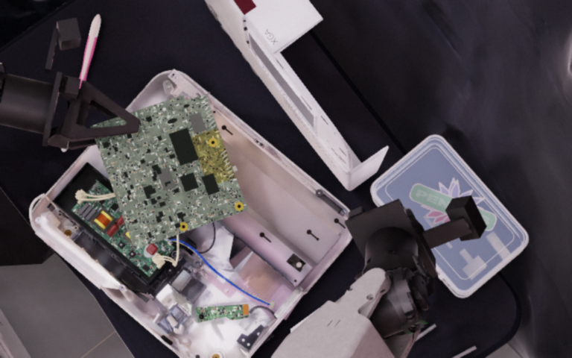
**Question:** distance camera the white projector top cover near (277, 27)
(a) 0.5 m
(b) 1.0 m
(c) 2.1 m
(d) 4.4 m
**Answer:** (c)

**Question:** Along the viewing direction, how far away is point (206, 239)?
(a) 3.6 m
(b) 2.3 m
(c) 5.7 m
(d) 9.0 m
**Answer:** (b)

**Question:** Please tell me the depth of the pink toothbrush near (91, 45) as seen from the camera.
(a) 5.7 m
(b) 2.3 m
(c) 3.7 m
**Answer:** (b)

**Question:** The green circuit board near (161, 162) and point (261, 17): distance?
(a) 0.8 m
(b) 0.4 m
(c) 1.5 m
(d) 0.2 m
**Answer:** (d)

**Question:** how far away is the blue wire near (209, 265) from the camera in this shot
(a) 7.6 m
(b) 2.3 m
(c) 4.2 m
**Answer:** (b)

**Question:** Estimate the camera's range to the green circuit board near (161, 162).
(a) 1.5 m
(b) 2.2 m
(c) 3.1 m
**Answer:** (b)

**Question:** Along the viewing direction, how far away is point (174, 174)?
(a) 4.5 m
(b) 1.1 m
(c) 0.5 m
(d) 2.2 m
**Answer:** (d)

**Question:** How far is point (272, 4) from where the picture was taken?
(a) 2.1 m
(b) 1.4 m
**Answer:** (a)

